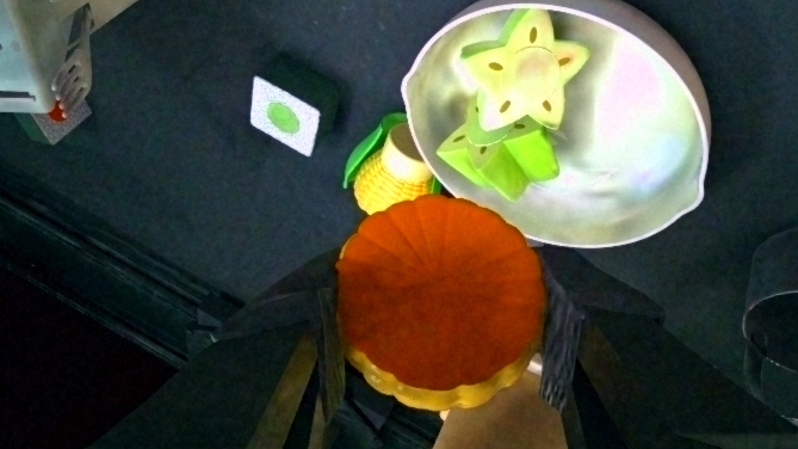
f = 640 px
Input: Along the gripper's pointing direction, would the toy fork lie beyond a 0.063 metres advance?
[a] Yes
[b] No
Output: [a]
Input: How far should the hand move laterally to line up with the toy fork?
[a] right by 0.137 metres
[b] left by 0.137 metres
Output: [b]
